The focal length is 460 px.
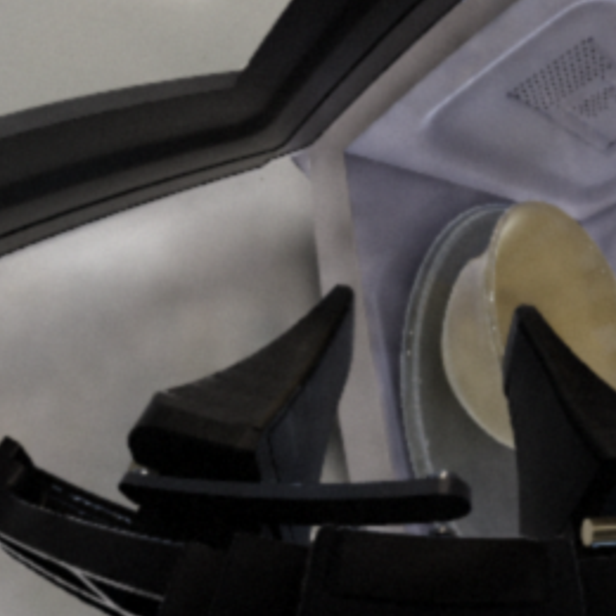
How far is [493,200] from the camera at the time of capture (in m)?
0.272

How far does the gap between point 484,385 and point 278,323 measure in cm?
11.1

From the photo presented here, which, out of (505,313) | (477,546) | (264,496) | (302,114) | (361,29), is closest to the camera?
(477,546)

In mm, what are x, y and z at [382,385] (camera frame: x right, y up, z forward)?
(30, -33, 190)

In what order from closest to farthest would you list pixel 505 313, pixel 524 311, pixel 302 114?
pixel 524 311 → pixel 302 114 → pixel 505 313

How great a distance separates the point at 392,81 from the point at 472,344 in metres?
0.120

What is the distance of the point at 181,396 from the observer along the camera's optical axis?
0.072 m

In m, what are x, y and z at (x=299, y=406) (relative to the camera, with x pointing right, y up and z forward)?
(-0.002, -0.017, 0.080)

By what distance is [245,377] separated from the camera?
3.21 inches

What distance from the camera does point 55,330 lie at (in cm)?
18.0

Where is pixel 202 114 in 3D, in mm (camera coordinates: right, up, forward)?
(-39, 64, 147)

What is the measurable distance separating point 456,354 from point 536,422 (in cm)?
8.7

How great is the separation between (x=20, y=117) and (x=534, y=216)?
20.4 centimetres

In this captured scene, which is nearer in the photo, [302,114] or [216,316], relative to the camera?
[302,114]

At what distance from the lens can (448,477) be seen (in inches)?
1.79

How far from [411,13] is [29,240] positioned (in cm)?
16.4

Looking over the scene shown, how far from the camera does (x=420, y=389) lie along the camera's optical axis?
0.193 meters

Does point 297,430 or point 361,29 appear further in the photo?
point 361,29

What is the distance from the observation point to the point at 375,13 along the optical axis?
12.3 centimetres

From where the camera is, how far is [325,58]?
0.464ft

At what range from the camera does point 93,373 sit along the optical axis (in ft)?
0.604

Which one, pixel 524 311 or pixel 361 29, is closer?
pixel 524 311

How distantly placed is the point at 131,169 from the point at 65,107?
1.91 inches
